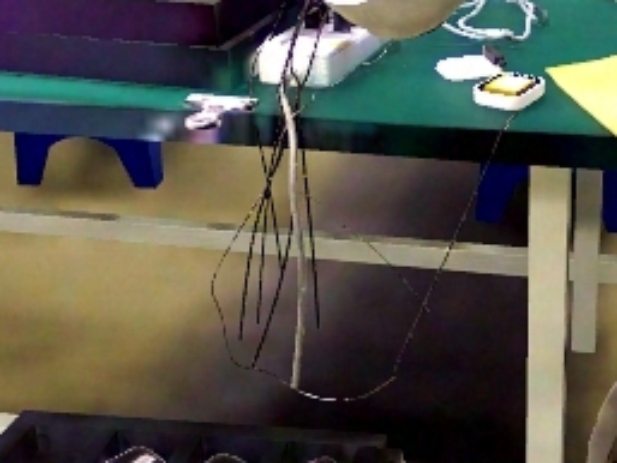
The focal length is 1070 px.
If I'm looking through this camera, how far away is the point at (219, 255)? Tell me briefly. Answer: 7.2 feet or so.
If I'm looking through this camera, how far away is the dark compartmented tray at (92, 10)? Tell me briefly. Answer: 2.7 feet or so.
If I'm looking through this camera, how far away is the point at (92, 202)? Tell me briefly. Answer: 8.1 feet or so.
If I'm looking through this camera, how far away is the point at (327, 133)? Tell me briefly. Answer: 2.5 feet or so.
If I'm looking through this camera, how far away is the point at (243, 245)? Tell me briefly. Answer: 6.3 feet or so.
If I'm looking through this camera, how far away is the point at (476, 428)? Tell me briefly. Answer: 5.4 feet or so.
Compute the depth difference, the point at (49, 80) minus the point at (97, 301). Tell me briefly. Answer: About -4.0 feet.
